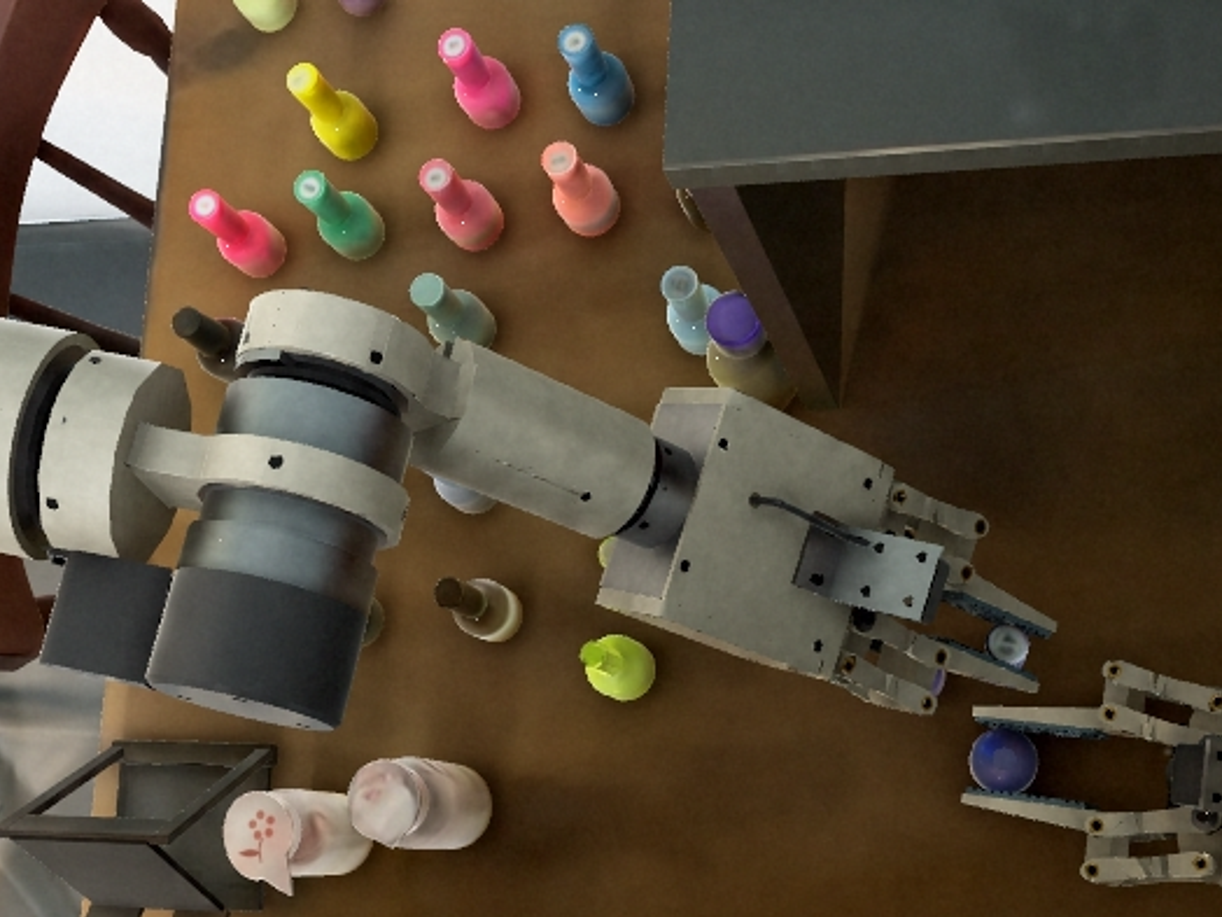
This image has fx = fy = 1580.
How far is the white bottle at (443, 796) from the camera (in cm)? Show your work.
Real span ≈ 4.2 cm
Endpoints: (443, 763), (443, 848)
Apparent span = 848 - 763 = 85 px
Distance = focal length × real span / apparent span = 1580 × 4.2 / 85 = 78.1 cm
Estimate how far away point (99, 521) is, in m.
0.45
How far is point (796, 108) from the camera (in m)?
0.48
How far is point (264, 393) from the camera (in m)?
0.45
